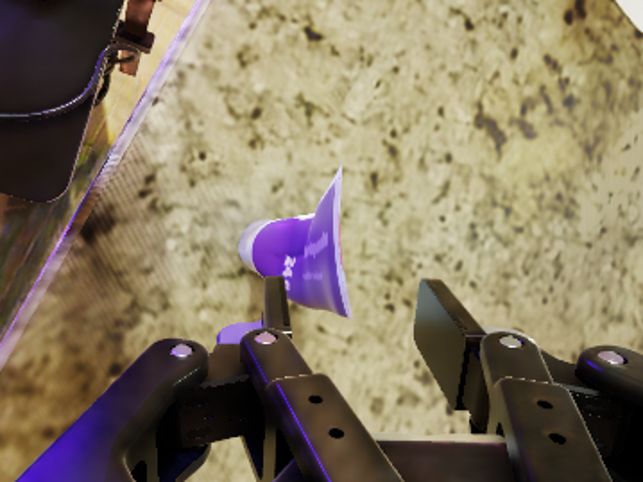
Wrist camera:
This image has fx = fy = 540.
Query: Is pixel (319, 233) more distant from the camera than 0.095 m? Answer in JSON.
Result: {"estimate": true}
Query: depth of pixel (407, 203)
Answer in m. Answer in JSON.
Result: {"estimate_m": 0.338}
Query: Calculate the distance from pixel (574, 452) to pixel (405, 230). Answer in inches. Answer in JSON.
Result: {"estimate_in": 10.0}
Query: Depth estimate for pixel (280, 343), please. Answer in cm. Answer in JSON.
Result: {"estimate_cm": 12.0}
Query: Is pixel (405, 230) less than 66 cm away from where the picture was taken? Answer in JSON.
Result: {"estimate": true}
